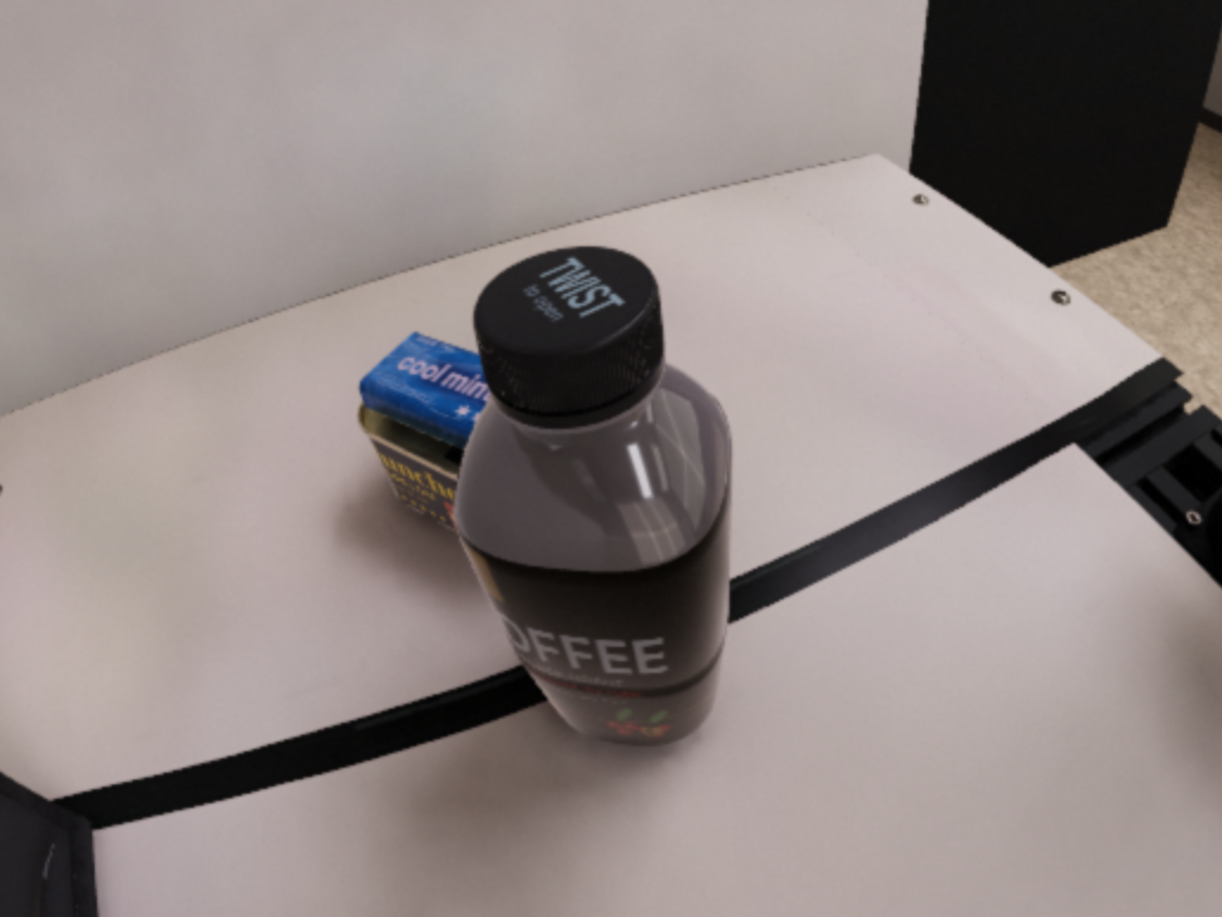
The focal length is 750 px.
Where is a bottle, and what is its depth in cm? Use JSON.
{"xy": [550, 560], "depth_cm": 15.6}
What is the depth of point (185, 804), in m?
0.203
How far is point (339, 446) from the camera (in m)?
0.348
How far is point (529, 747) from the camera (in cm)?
23.5
